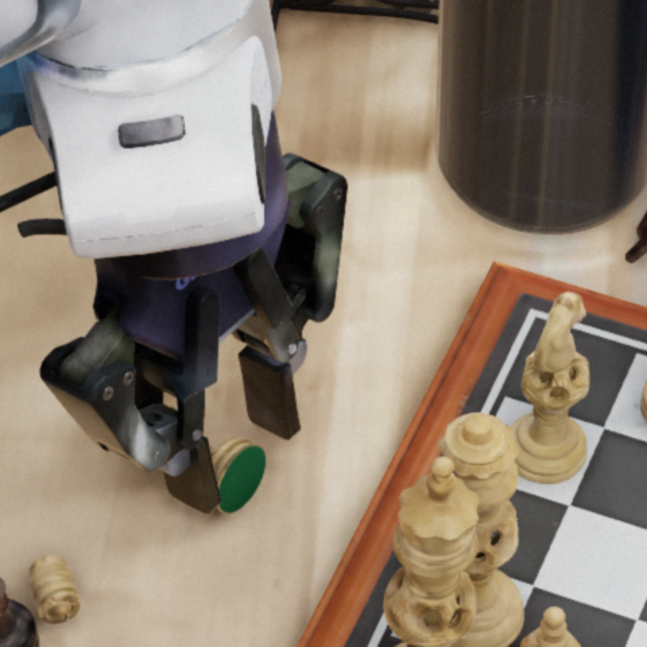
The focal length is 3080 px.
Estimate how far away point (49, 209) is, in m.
1.265
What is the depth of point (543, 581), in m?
1.115
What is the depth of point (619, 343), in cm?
119.0
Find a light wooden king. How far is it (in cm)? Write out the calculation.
Pixel: (426, 618)
Opposite edges: (393, 551), (476, 553)
Size in pixels = √((476 - 393)² + (553 - 551)²) = 83 px
Actual size ≈ 2.7 cm
Distance from the camera = focal length · actual size / size in pixels = 3080 · 2.7 / 83 = 100.2 cm
